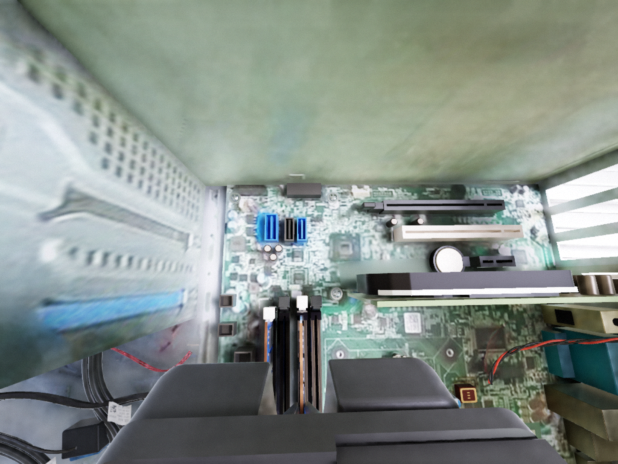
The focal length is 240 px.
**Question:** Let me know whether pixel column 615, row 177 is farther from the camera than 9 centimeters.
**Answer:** Yes

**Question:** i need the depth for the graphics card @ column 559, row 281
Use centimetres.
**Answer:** 10.4

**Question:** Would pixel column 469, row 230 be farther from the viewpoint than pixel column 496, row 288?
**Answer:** Yes

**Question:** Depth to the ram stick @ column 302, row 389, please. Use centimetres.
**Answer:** 11.4

